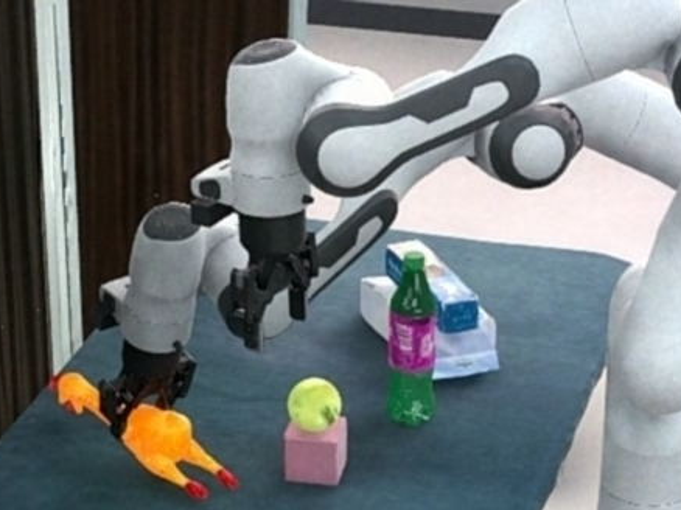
Does a 3.1 centimeters opening suffice to grasp the green plastic bottle seen at column 406, row 355 across its width? (yes/no)
Answer:
no
How wide does the hand have to open to take the yellow ball? Give it in cm. Round it. Reply in plain English.
Answer:
It's about 7 centimeters across.
What's the distance from my viewpoint to the green plastic bottle seen at column 406, row 355? Give it in cm. Round it. Reply in plain English.
Answer:
It's about 305 centimeters away.
How far is it from the green plastic bottle seen at column 406, row 355 over to the pink block seen at column 319, row 467? Give it in cm. Round it. Reply in plain English.
Answer:
Roughly 21 centimeters in a straight line.
How far does the camera sit from the yellow rubber chicken seen at column 159, row 433? Give it in cm. Round it. Reply in plain English.
Answer:
It's 293 centimeters away.
